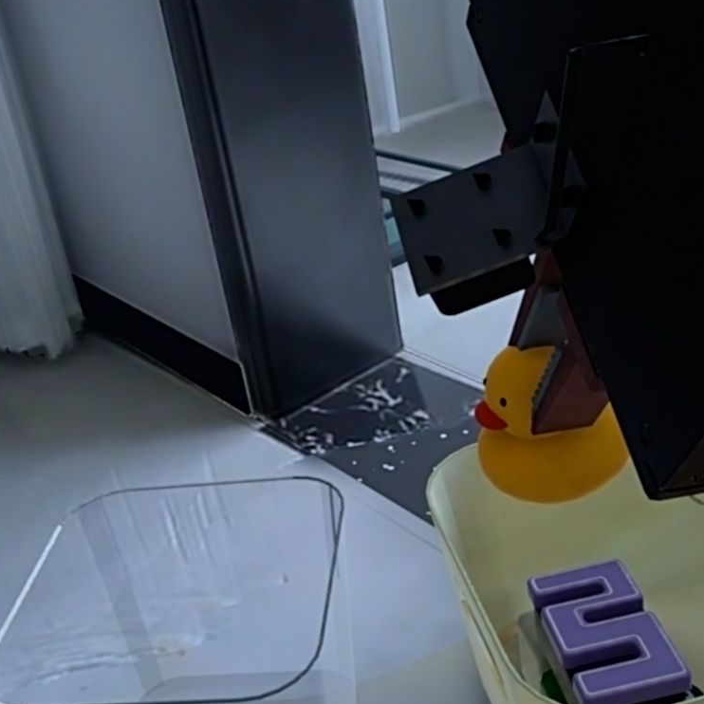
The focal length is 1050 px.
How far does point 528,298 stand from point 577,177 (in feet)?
0.277

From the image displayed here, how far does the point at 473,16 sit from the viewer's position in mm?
267

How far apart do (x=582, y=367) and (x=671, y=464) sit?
47 mm

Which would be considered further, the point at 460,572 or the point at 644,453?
the point at 460,572

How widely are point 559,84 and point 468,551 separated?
0.281 m

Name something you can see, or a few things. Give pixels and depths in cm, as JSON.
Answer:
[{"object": "purple number toy", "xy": [572, 620], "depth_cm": 40.0}]

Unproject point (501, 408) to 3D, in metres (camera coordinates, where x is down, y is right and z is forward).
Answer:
(0.017, 0.044, 0.309)

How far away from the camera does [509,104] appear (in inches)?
9.88

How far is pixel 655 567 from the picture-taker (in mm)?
494

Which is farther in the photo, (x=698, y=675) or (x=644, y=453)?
(x=698, y=675)

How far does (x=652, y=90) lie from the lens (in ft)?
0.591

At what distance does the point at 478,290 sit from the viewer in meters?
0.237

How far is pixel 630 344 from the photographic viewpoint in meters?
0.204

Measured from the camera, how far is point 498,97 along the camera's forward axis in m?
0.257

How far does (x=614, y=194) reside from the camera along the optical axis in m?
0.201

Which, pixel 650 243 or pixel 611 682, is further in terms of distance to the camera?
pixel 611 682

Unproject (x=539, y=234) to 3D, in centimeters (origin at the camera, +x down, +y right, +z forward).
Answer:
(-2.5, 4.0, 22.2)
